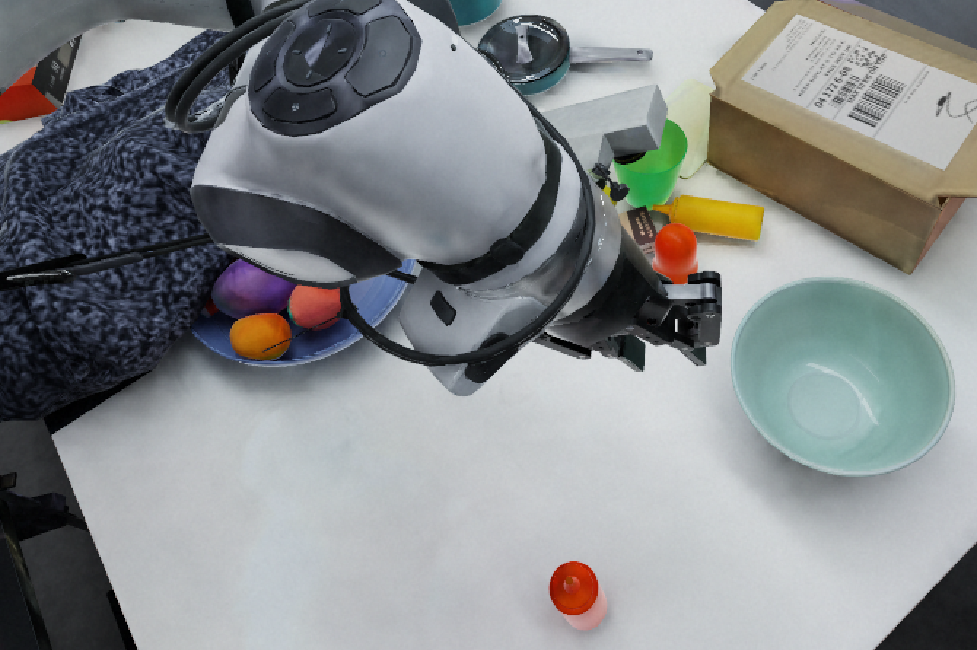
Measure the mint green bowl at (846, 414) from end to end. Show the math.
True span ≈ 16.7 cm
Opposite edges: (732, 376), (955, 376)
Span in the image = 955 - 732 = 223 px
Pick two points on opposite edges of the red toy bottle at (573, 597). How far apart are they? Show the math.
True span ≈ 3.4 cm
Opposite edges: (555, 607), (600, 584)
Span in the image = √((600 - 555)² + (607 - 584)²) = 51 px
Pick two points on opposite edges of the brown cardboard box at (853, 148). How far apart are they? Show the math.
True span ≈ 22.1 cm
Opposite edges: (813, 222), (921, 27)
Span in the image = √((921 - 813)² + (222 - 27)²) = 223 px
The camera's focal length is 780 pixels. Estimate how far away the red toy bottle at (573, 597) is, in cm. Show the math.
Depth = focal length × true span / span in the image = 780 × 3.4 / 51 = 52.0 cm
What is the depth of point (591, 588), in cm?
54.0
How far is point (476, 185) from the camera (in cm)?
31.1
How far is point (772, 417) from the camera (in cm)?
66.3
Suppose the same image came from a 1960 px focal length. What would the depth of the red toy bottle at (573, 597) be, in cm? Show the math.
Depth = focal length × true span / span in the image = 1960 × 3.4 / 51 = 130.7 cm
